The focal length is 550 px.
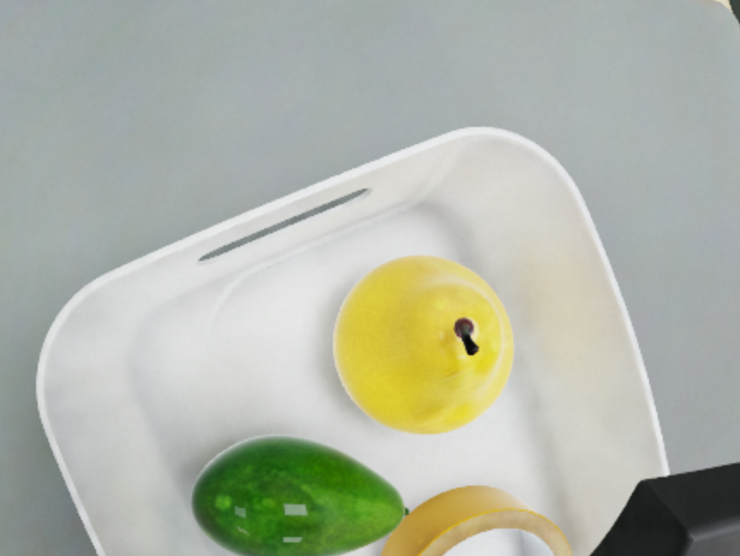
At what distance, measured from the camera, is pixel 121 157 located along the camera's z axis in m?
0.245

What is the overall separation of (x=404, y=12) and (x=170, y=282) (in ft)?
0.640

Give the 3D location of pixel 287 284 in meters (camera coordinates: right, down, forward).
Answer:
(-0.038, 0.003, 0.254)

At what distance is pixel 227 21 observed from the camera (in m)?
0.261

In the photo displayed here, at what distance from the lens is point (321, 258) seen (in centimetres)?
25.8

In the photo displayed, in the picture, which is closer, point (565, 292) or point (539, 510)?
point (565, 292)

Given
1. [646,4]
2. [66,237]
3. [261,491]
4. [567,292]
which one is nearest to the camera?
[261,491]

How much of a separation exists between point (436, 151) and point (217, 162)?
118 mm

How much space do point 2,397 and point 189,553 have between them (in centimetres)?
12.3

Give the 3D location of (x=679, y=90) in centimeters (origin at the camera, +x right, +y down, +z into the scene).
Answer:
(21.1, -12.6, 31.9)

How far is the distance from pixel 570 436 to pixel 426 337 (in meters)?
0.120

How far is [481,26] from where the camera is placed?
0.951 ft

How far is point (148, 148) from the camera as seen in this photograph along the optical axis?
9.77 inches

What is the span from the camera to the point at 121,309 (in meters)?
0.193

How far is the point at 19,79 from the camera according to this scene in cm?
23.6

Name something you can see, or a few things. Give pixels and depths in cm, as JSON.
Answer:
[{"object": "green avocado", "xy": [272, 507], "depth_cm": 19.2}, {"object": "yellow pear", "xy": [430, 321], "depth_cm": 17.7}]

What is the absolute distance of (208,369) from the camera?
0.244 m

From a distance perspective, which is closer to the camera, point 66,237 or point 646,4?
point 66,237
